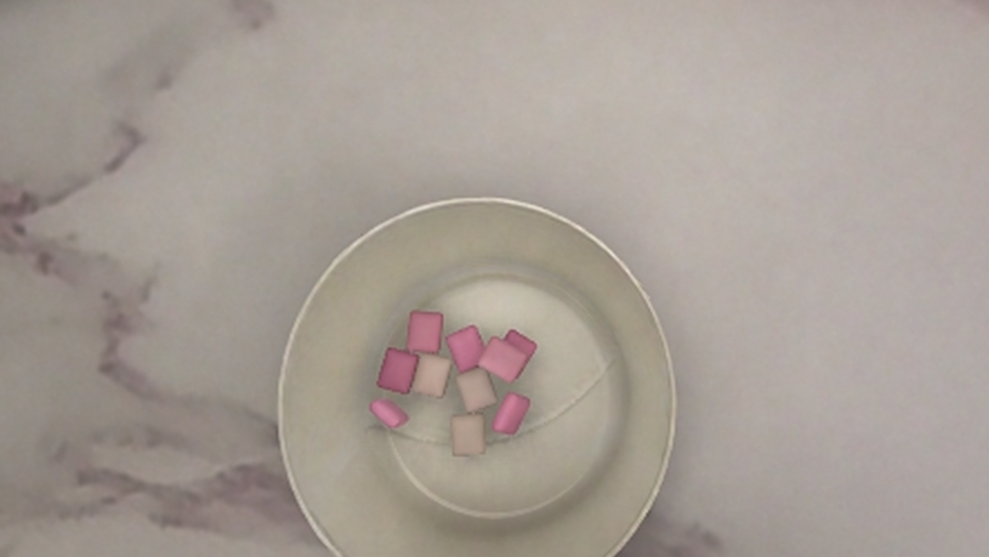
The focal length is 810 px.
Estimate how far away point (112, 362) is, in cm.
28.7
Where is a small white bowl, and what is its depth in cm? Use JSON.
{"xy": [413, 509], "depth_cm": 27.5}
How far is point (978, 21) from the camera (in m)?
0.307
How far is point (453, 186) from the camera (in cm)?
29.6
